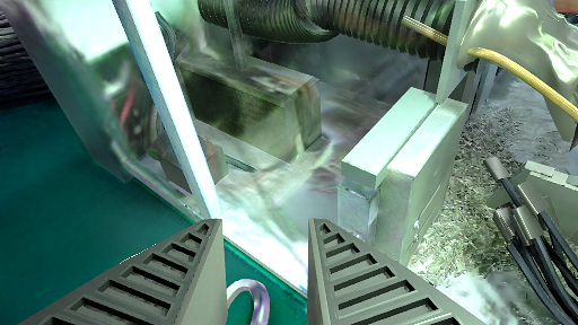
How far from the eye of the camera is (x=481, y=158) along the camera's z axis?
27.5 centimetres

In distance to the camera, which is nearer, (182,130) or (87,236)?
(182,130)

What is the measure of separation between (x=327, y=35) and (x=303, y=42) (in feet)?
0.063

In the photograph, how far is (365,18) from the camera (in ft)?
0.650

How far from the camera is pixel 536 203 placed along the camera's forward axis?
0.163 metres

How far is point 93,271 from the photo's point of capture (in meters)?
0.254

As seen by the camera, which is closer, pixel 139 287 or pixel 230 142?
pixel 139 287

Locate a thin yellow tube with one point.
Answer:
(526, 78)

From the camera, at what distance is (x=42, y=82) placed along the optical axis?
408mm

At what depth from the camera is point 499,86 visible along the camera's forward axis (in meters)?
0.342

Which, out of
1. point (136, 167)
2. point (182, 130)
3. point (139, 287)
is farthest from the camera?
point (136, 167)

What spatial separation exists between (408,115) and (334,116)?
0.153 meters

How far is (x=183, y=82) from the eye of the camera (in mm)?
322

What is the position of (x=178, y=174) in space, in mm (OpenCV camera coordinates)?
(-79, 9, 271)

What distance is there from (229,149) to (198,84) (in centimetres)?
6.0

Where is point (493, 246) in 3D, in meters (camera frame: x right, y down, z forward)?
(0.121, 0.049, 0.221)

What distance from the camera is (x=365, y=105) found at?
340 millimetres
